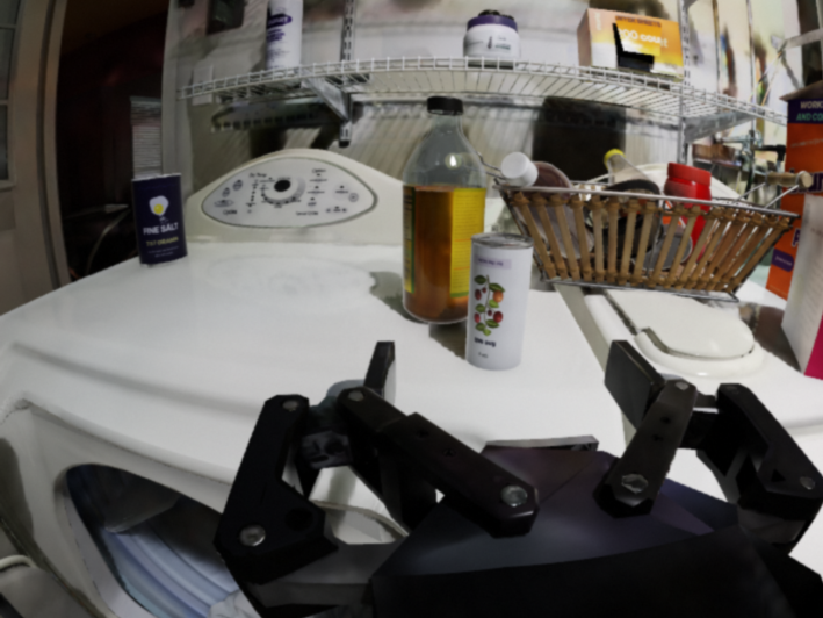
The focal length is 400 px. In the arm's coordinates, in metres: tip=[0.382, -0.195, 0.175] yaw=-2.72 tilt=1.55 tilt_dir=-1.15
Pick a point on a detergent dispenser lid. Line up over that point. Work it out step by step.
Detergent dispenser lid: pixel (705, 342)
Going straight down, the gripper lands at: (483, 506)
Error right in the image ~ 0.186 m
Error up in the image ~ 0.090 m
Image right, in the arm's axes = (cos(yaw), sin(yaw)) = (cos(-2.72), sin(-2.72)) = (-0.912, -0.409)
Image up, in the arm's axes = (-sin(yaw), cos(yaw)) = (0.409, -0.912)
Move = error right * image right + error up * image up = 0.186 * (-0.912, -0.409) + 0.090 * (0.409, -0.912) = (-0.133, -0.158) m
New position = tip + move = (0.382, -0.195) + (-0.133, -0.158) = (0.249, -0.353) m
Length of the move = sqrt((-0.133)**2 + (-0.158)**2) = 0.207 m
Already lined up (within 0.02 m)? 0.207 >= 0.02, so no
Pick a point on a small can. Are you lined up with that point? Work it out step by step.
Small can: pixel (502, 339)
Going straight down, the gripper lands at: (483, 506)
Error right in the image ~ 0.014 m
Error up in the image ~ 0.080 m
Image right, in the arm's axes = (cos(yaw), sin(yaw)) = (cos(-2.72), sin(-2.72)) = (-0.912, -0.409)
Image up, in the arm's axes = (-sin(yaw), cos(yaw)) = (0.409, -0.912)
Move = error right * image right + error up * image up = 0.014 * (-0.912, -0.409) + 0.080 * (0.409, -0.912) = (0.020, -0.079) m
New position = tip + move = (0.382, -0.195) + (0.020, -0.079) = (0.402, -0.274) m
Length of the move = sqrt(0.020**2 + (-0.079)**2) = 0.081 m
Lined up (within 0.02 m)? 0.081 >= 0.02, so no
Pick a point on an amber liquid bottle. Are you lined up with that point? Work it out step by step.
Amber liquid bottle: pixel (434, 278)
Going straight down, the gripper lands at: (483, 506)
Error right in the image ~ -0.030 m
Error up in the image ~ 0.156 m
Image right, in the arm's axes = (cos(yaw), sin(yaw)) = (cos(-2.72), sin(-2.72)) = (-0.912, -0.409)
Image up, in the arm's axes = (-sin(yaw), cos(yaw)) = (0.409, -0.912)
Move = error right * image right + error up * image up = -0.030 * (-0.912, -0.409) + 0.156 * (0.409, -0.912) = (0.091, -0.130) m
New position = tip + move = (0.382, -0.195) + (0.091, -0.130) = (0.473, -0.325) m
Length of the move = sqrt(0.091**2 + (-0.130)**2) = 0.159 m
Lined up (within 0.02 m)? 0.159 >= 0.02, so no
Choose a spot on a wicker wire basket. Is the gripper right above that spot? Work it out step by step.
Wicker wire basket: pixel (684, 271)
Going straight down, the gripper lands at: (483, 506)
Error right in the image ~ 0.224 m
Error up in the image ~ 0.192 m
Image right, in the arm's axes = (cos(yaw), sin(yaw)) = (cos(-2.72), sin(-2.72)) = (-0.912, -0.409)
Image up, in the arm's axes = (-sin(yaw), cos(yaw)) = (0.409, -0.912)
Move = error right * image right + error up * image up = 0.224 * (-0.912, -0.409) + 0.192 * (0.409, -0.912) = (-0.126, -0.267) m
New position = tip + move = (0.382, -0.195) + (-0.126, -0.267) = (0.256, -0.462) m
Length of the move = sqrt((-0.126)**2 + (-0.267)**2) = 0.295 m
Lined up (within 0.02 m)? 0.295 >= 0.02, so no
